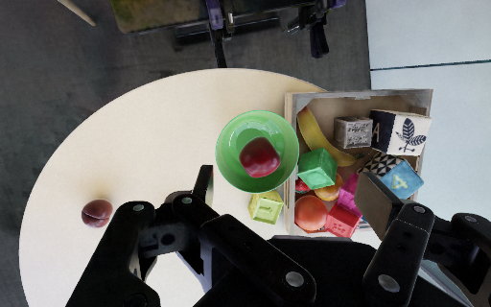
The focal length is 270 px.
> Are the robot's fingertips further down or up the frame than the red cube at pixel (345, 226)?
up
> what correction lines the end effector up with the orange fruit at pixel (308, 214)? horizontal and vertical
10.7 cm right, 24.3 cm down
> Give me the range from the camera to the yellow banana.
53.6 cm
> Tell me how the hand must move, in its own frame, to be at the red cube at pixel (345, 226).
17.9 cm right, 26.2 cm down, 28.6 cm forward
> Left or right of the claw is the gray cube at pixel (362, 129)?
right
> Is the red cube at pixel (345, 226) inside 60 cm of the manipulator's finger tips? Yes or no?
yes
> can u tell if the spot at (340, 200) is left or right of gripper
right
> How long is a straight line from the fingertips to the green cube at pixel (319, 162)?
35.5 cm
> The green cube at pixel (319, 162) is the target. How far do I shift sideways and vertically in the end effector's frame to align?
12.0 cm right, 13.1 cm down
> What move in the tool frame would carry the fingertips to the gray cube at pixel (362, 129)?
20.7 cm right, 8.0 cm down, 34.7 cm forward
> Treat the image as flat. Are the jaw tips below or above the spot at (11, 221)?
above
